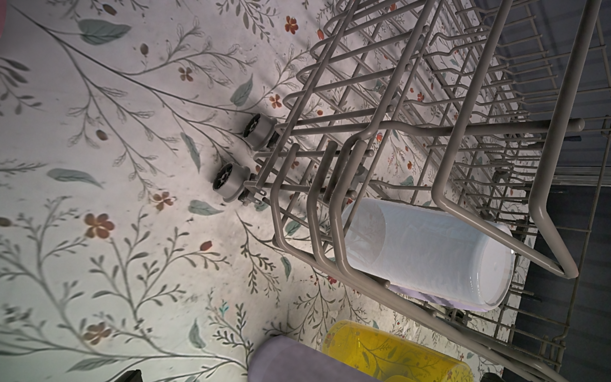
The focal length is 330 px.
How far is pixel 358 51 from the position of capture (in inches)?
9.08

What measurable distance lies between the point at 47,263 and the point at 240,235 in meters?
0.141

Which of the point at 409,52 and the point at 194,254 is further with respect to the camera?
the point at 194,254

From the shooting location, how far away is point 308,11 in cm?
34.0

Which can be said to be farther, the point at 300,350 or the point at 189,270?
the point at 300,350

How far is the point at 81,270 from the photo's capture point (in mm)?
229

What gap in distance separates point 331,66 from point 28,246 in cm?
31.1

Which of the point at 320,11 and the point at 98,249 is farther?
the point at 320,11

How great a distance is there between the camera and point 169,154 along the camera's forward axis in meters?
0.261

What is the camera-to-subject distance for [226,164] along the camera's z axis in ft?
0.919

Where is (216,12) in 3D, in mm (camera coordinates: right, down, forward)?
(-76, -153, 279)

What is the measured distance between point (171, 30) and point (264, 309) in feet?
0.860

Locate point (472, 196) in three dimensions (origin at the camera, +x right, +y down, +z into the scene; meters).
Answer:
(0.251, 0.008, 0.491)

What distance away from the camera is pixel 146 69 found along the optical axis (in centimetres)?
24.7

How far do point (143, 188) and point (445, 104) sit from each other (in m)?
0.461

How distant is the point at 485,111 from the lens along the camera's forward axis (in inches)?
24.09

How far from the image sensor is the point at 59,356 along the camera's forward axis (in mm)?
224
